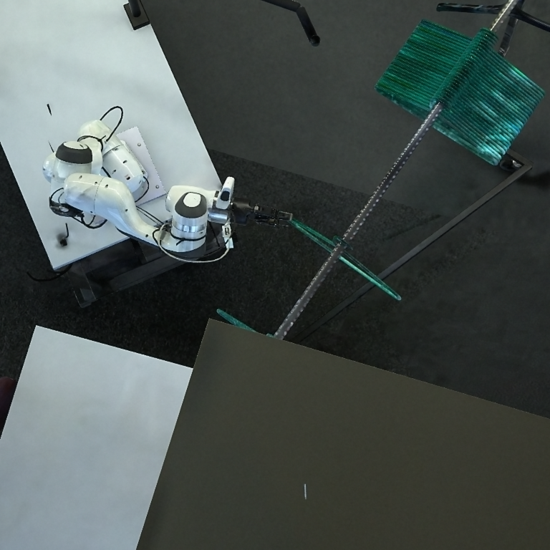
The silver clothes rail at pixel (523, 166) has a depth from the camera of 5.83 m.
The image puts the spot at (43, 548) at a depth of 5.01 m.
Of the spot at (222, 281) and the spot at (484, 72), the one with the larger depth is the spot at (222, 281).
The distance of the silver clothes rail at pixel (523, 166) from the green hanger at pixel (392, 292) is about 1.57 m.
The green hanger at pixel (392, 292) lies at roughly 4.44 m from the camera.
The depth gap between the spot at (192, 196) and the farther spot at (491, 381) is 1.40 m.
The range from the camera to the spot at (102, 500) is 5.04 m.
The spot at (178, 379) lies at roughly 5.11 m from the camera.
